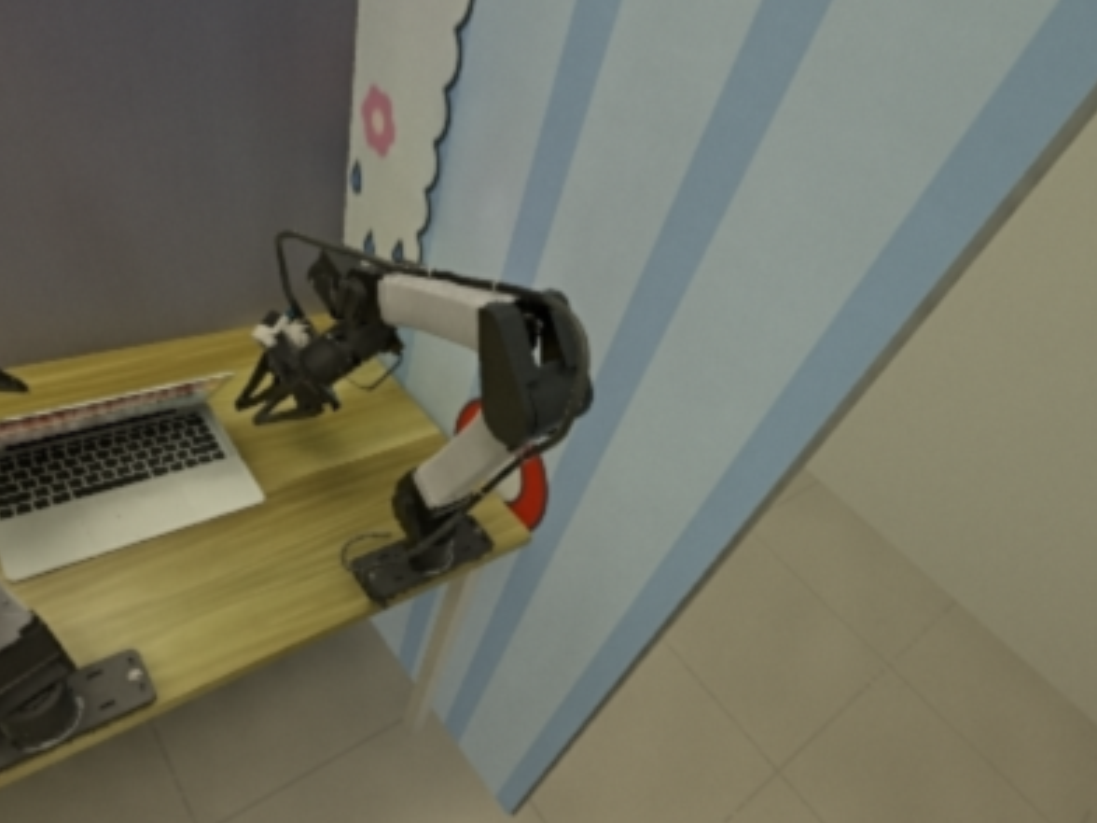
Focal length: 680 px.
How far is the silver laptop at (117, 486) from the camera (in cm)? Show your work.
Actual size ≈ 18.2 cm
Endpoints: (91, 400), (136, 545)
Apparent size = √((136 - 91)² + (545 - 400)²) = 152 px
Distance = focal length · actual size / apparent size = 680 · 18.2 / 152 = 81.4 cm
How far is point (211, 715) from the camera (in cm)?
145.0
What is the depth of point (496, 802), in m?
1.484
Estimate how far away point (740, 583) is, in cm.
210.4
